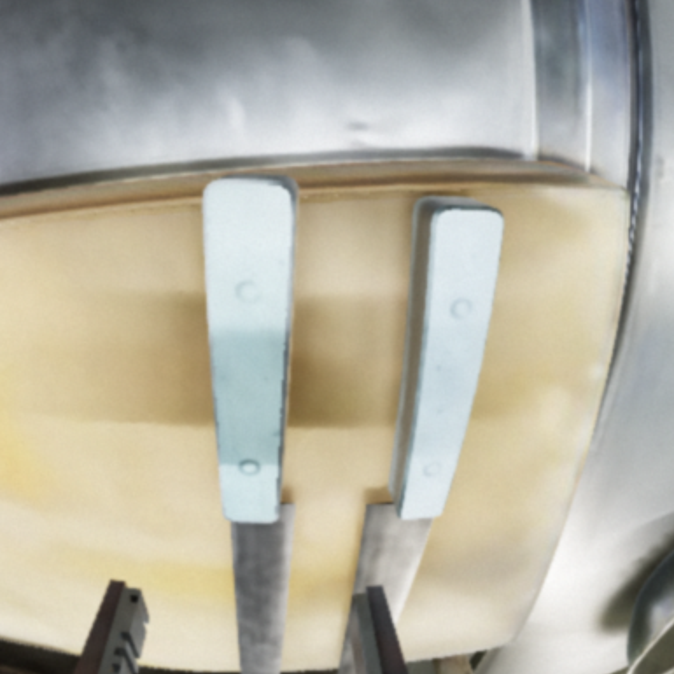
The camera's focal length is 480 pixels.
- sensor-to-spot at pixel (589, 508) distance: 31.0 cm
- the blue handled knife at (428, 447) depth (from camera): 17.1 cm
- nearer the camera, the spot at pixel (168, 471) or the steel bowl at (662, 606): the spot at pixel (168, 471)
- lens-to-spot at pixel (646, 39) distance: 18.7 cm
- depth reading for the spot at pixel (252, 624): 21.8 cm
